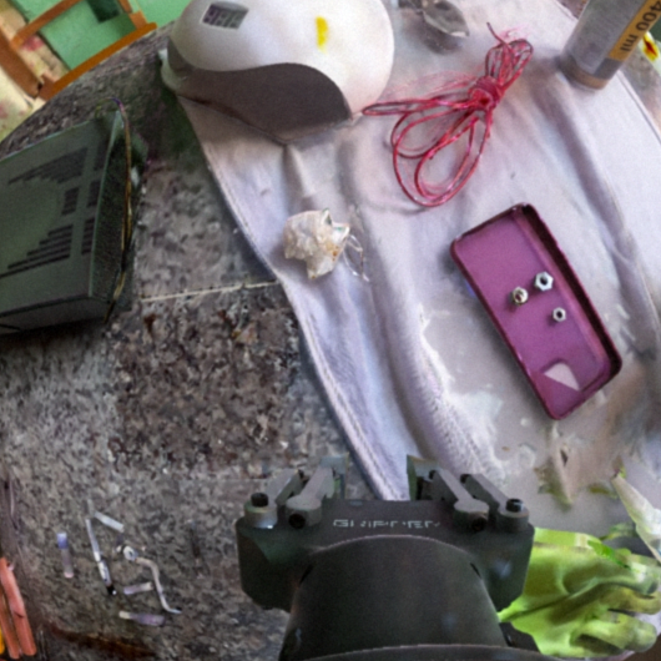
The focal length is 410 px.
<question>How far sideways, vertically and forward or back is the spray can at <614, 23> from the tool tip? Round it. Reply in plain English.</question>
<answer>8 inches right, 14 inches up and 0 inches forward in the hand's frame.</answer>
<question>As seen by the hand camera, should the hand move up or down to line up on the small metal bracket at <449, 21>? Answer in a sentence.</question>
<answer>Shift up, then it points at the small metal bracket at <449, 21>.</answer>
<question>How far does the arm still need to advance before the fingertips are even with the small metal bracket at <449, 21>? Round it. Tell me briefly.</question>
<answer>3 inches or so.</answer>
